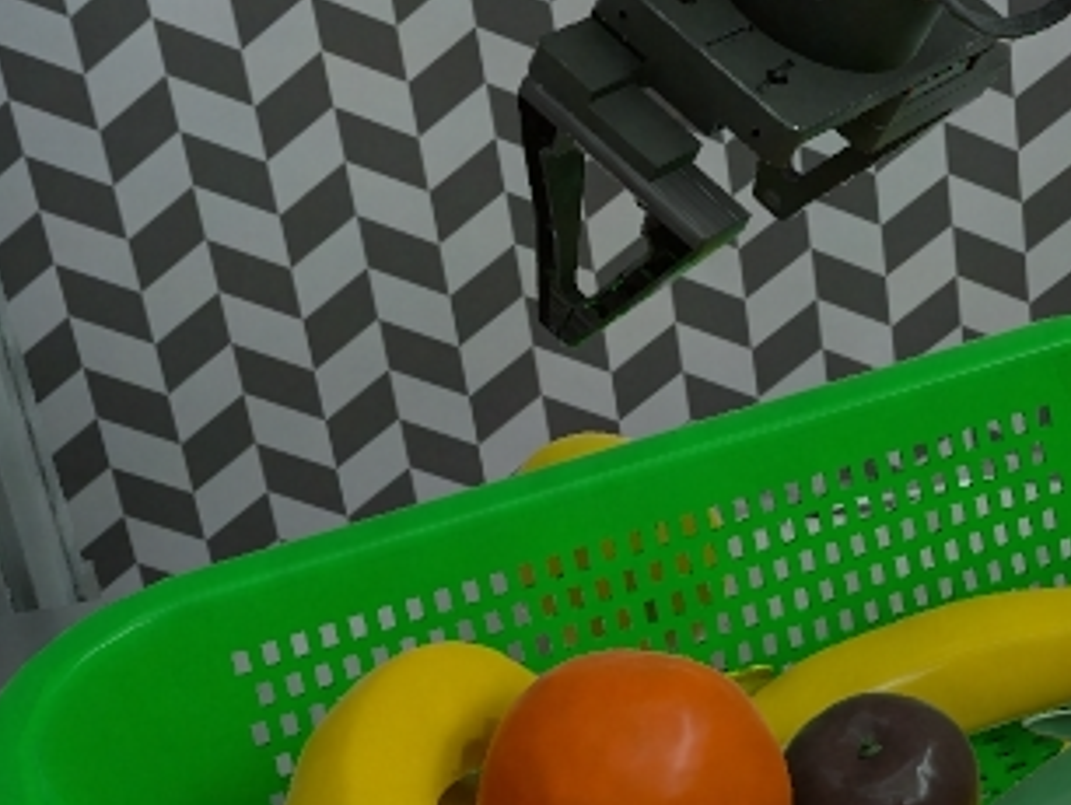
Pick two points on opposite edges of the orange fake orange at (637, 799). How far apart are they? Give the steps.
Actual size ≈ 7.4 cm
Opposite edges: (476, 799), (791, 799)
Size in the image = 791 - 476 = 315 px
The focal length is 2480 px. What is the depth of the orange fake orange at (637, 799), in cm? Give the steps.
Depth = focal length · actual size / size in the image = 2480 · 7.4 / 315 = 58.3 cm
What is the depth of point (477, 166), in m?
0.832
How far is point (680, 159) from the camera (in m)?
0.593
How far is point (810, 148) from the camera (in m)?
0.848
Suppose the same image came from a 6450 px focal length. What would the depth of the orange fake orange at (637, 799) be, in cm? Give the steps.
Depth = focal length · actual size / size in the image = 6450 · 7.4 / 315 = 151.5 cm
